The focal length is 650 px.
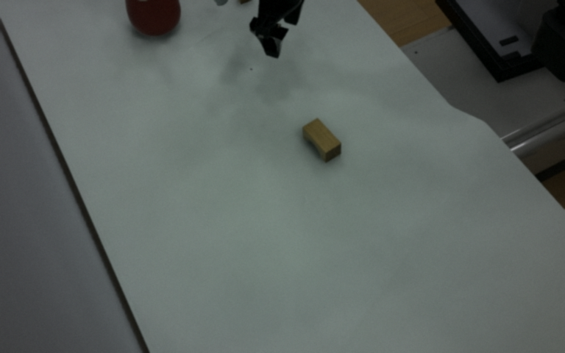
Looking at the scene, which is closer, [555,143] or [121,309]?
[121,309]

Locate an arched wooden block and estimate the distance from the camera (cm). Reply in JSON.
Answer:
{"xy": [319, 137], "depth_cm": 94.8}

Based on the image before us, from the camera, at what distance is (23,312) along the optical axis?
31.7 centimetres

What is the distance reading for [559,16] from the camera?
87.0 centimetres

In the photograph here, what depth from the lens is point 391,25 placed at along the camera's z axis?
7.099 feet

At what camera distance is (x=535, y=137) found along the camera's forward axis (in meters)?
1.432

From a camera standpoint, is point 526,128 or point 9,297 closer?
point 9,297

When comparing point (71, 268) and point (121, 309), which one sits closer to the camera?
point (71, 268)

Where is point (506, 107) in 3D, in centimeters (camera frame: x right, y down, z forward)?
(50.4, -15.6, 145.7)

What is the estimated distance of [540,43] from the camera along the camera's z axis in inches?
35.07

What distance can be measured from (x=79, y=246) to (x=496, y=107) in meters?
1.054

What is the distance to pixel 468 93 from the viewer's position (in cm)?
148.4

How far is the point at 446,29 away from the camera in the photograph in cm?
162.4

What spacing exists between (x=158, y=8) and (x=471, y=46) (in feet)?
2.690

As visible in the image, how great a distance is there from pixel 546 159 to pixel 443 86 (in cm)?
30.3

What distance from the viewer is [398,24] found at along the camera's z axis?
7.099 feet

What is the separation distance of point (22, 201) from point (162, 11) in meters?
0.653

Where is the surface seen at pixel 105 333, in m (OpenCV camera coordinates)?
(-0.158, 0.140, 0.577)
